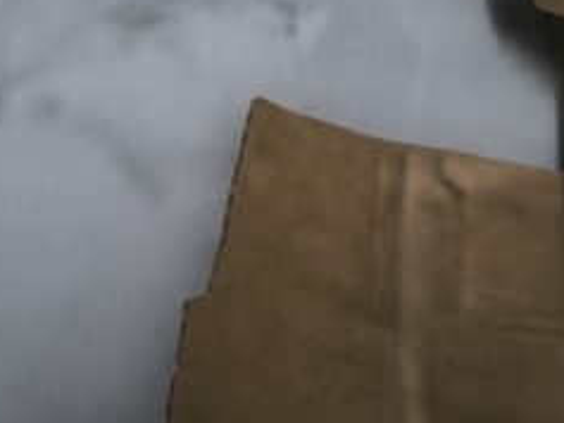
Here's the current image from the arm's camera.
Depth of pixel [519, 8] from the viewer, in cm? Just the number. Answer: 14.2
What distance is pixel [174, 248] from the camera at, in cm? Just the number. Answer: 10.9
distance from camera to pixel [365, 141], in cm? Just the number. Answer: 11.5
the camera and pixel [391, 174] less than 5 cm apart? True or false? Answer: False
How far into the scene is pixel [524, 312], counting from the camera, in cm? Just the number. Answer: 11.0
